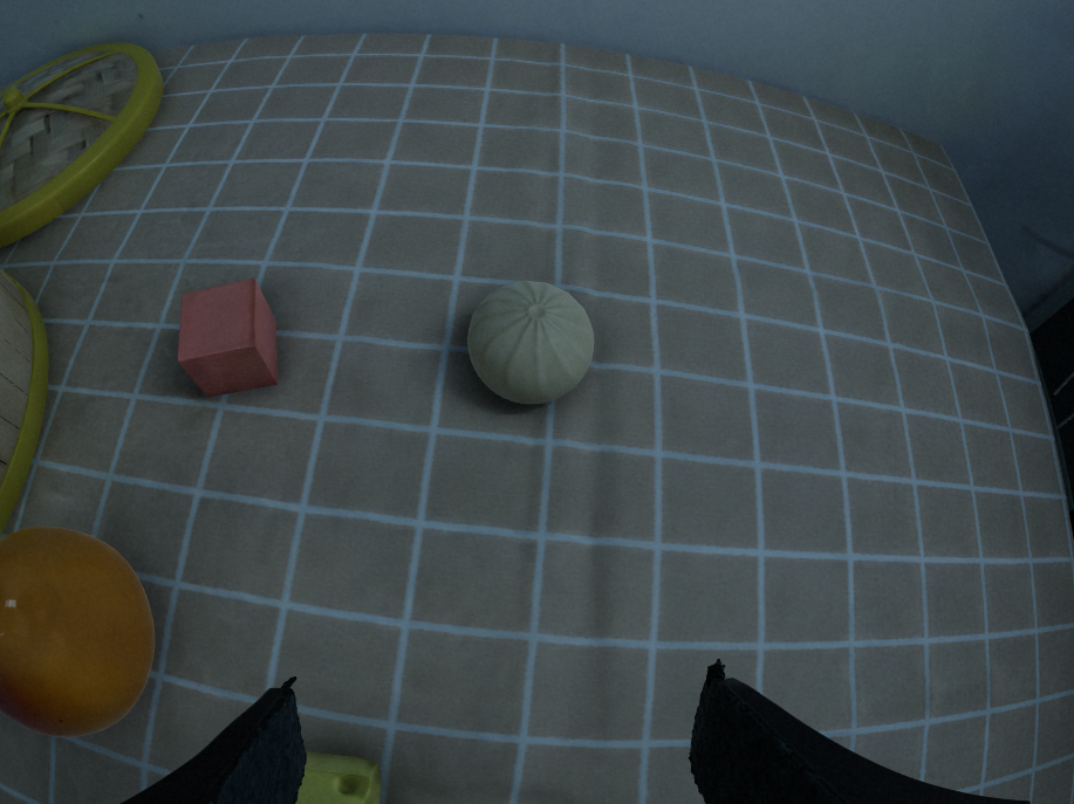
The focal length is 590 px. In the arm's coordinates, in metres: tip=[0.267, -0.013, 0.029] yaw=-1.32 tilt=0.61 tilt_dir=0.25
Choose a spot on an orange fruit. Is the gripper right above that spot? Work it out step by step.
Orange fruit: pixel (9, 604)
Going straight down, the gripper lands at: (484, 695)
Gap right in the image ≈ -0.139 m
Gap up in the image ≈ 0.015 m
Image right, in the arm's axes = (cos(yaw), sin(yaw)) = (cos(-1.32), sin(-1.32)) = (0.248, -0.969)
Image up, in the arm's axes = (-sin(yaw), cos(yaw)) = (0.969, 0.248)
Move = gap right · image right + gap up · image up = -0.139 · (0.248, -0.969) + 0.015 · (0.969, 0.248) = (-0.020, 0.138) m
New position = tip + move = (0.267, -0.013) + (-0.020, 0.138) = (0.247, 0.125) m
Distance to move = √((-0.020)² + 0.138²) = 0.139 m
Lined up (within 0.02 m)? 0.139 ≥ 0.02, so no
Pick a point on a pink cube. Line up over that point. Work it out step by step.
Pink cube: pixel (212, 316)
Going straight down, the gripper lands at: (484, 695)
Gap right in the image ≈ -0.110 m
Gap up in the image ≈ 0.140 m
Image right, in the arm's axes = (cos(yaw), sin(yaw)) = (cos(-1.32), sin(-1.32)) = (0.248, -0.969)
Image up, in the arm's axes = (-sin(yaw), cos(yaw)) = (0.969, 0.248)
Move = gap right · image right + gap up · image up = -0.110 · (0.248, -0.969) + 0.140 · (0.969, 0.248) = (0.108, 0.141) m
New position = tip + move = (0.267, -0.013) + (0.108, 0.141) = (0.375, 0.128) m
Distance to move = √(0.108² + 0.141²) = 0.178 m
Lined up to begin with (within 0.02 m)? 0.178 ≥ 0.02, so no
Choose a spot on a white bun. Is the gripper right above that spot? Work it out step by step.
White bun: pixel (508, 344)
Going straight down, the gripper lands at: (484, 695)
Gap right in the image ≈ 0.009 m
Gap up in the image ≈ 0.125 m
Image right, in the arm's axes = (cos(yaw), sin(yaw)) = (cos(-1.32), sin(-1.32)) = (0.248, -0.969)
Image up, in the arm's axes = (-sin(yaw), cos(yaw)) = (0.969, 0.248)
Move = gap right · image right + gap up · image up = 0.009 · (0.248, -0.969) + 0.125 · (0.969, 0.248) = (0.123, 0.022) m
New position = tip + move = (0.267, -0.013) + (0.123, 0.022) = (0.390, 0.009) m
Distance to move = √(0.123² + 0.022²) = 0.125 m
Lined up (within 0.02 m)? 0.125 ≥ 0.02, so no
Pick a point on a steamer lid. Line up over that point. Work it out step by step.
Steamer lid: pixel (19, 178)
Going straight down, the gripper lands at: (484, 695)
Gap right in the image ≈ -0.295 m
Gap up in the image ≈ 0.269 m
Image right, in the arm's axes = (cos(yaw), sin(yaw)) = (cos(-1.32), sin(-1.32)) = (0.248, -0.969)
Image up, in the arm's axes = (-sin(yaw), cos(yaw)) = (0.969, 0.248)
Move = gap right · image right + gap up · image up = -0.295 · (0.248, -0.969) + 0.269 · (0.969, 0.248) = (0.188, 0.353) m
New position = tip + move = (0.267, -0.013) + (0.188, 0.353) = (0.455, 0.340) m
Distance to move = √(0.188² + 0.353²) = 0.400 m
Lined up to begin with (within 0.02 m)? 0.400 ≥ 0.02, so no
